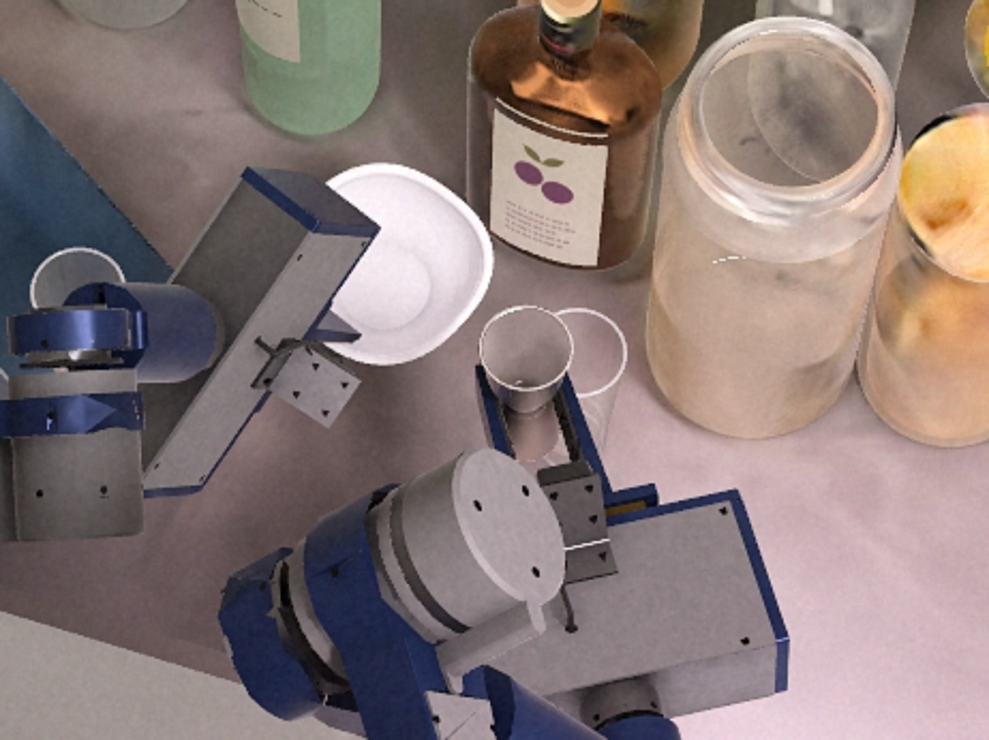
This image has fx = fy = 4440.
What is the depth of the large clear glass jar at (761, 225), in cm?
207.3
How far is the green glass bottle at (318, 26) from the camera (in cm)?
220.4
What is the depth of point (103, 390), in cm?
183.5
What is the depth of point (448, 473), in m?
1.613
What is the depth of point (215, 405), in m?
2.006
